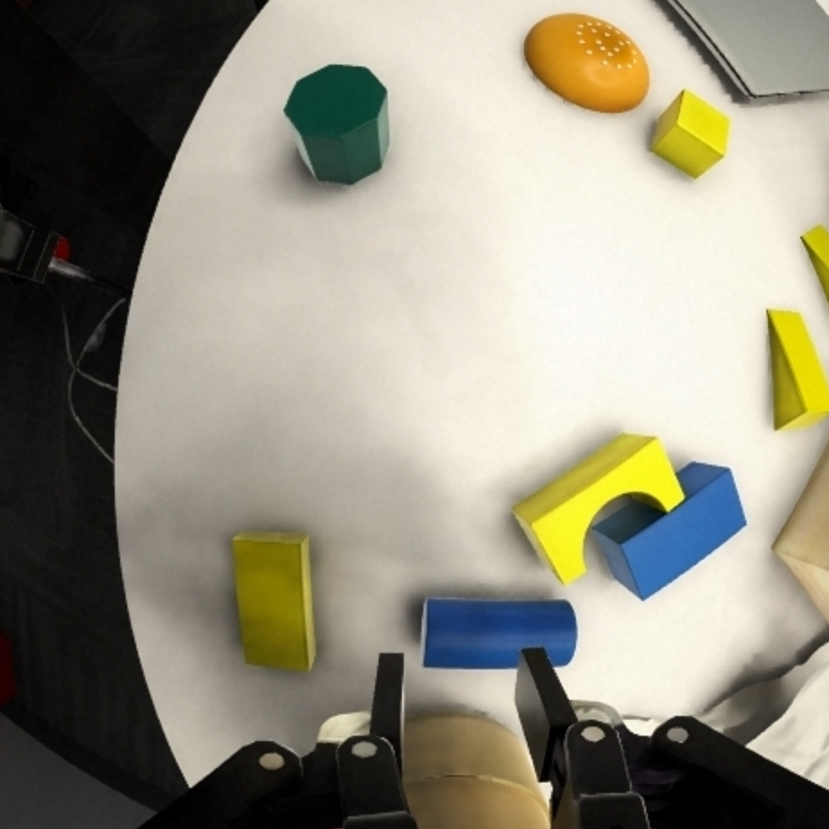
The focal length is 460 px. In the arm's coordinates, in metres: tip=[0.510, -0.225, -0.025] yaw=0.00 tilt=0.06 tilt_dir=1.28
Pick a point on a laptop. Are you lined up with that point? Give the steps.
Laptop: pixel (767, 56)
Spot straight below the gripper: (449, 616)
Gap right in the picture ≈ 0.218 m
Gap up in the picture ≈ 0.309 m
Picture right, in the arm's axes = (cos(yaw), sin(yaw)) = (cos(0.00), sin(0.00)) = (1.000, 0.000)
Picture up, in the arm's axes = (-sin(yaw), cos(yaw)) = (0.000, 1.000)
Move = gap right · picture right + gap up · picture up = 0.218 · (1.000, 0.000) + 0.309 · (0.000, 1.000) = (0.218, 0.309) m
Target = tip + move = (0.510, -0.225) + (0.218, 0.309) = (0.728, 0.084) m
Length of the move = √(0.218² + 0.309²) = 0.378 m
Lined up (within 0.02 m)? 0.378 ≥ 0.02, so no
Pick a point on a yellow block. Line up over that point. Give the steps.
Yellow block: pixel (261, 580)
Spot straight below the gripper: (449, 616)
Gap right in the picture ≈ -0.075 m
Gap up in the picture ≈ 0.009 m
Picture right, in the arm's axes = (cos(yaw), sin(yaw)) = (cos(0.00), sin(0.00)) = (1.000, 0.000)
Picture up, in the arm's axes = (-sin(yaw), cos(yaw)) = (0.000, 1.000)
Move = gap right · picture right + gap up · picture up = -0.075 · (1.000, 0.000) + 0.009 · (0.000, 1.000) = (-0.075, 0.009) m
Target = tip + move = (0.510, -0.225) + (-0.075, 0.009) = (0.435, -0.216) m
Length of the move = √((-0.075)² + 0.009²) = 0.076 m
Lined up to begin with (within 0.02 m)? 0.076 ≥ 0.02, so no
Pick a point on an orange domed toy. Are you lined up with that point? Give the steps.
Orange domed toy: pixel (575, 70)
Spot straight below the gripper: (449, 616)
Gap right in the picture ≈ 0.066 m
Gap up in the picture ≈ 0.245 m
Picture right, in the arm's axes = (cos(yaw), sin(yaw)) = (cos(0.00), sin(0.00)) = (1.000, 0.000)
Picture up, in the arm's axes = (-sin(yaw), cos(yaw)) = (0.000, 1.000)
Move = gap right · picture right + gap up · picture up = 0.066 · (1.000, 0.000) + 0.245 · (0.000, 1.000) = (0.066, 0.245) m
Target = tip + move = (0.510, -0.225) + (0.066, 0.245) = (0.576, 0.020) m
Length of the move = √(0.066² + 0.245²) = 0.254 m
Lined up (within 0.02 m)? 0.254 ≥ 0.02, so no
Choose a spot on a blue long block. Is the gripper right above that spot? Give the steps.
Blue long block: pixel (675, 542)
Spot straight below the gripper: (449, 616)
Gap right in the picture ≈ 0.091 m
Gap up in the picture ≈ 0.026 m
Picture right, in the arm's axes = (cos(yaw), sin(yaw)) = (cos(0.00), sin(0.00)) = (1.000, 0.000)
Picture up, in the arm's axes = (-sin(yaw), cos(yaw)) = (0.000, 1.000)
Move = gap right · picture right + gap up · picture up = 0.091 · (1.000, 0.000) + 0.026 · (0.000, 1.000) = (0.091, 0.026) m
Target = tip + move = (0.510, -0.225) + (0.091, 0.026) = (0.601, -0.199) m
Length of the move = √(0.091² + 0.026²) = 0.095 m
Lined up (within 0.02 m)? 0.095 ≥ 0.02, so no
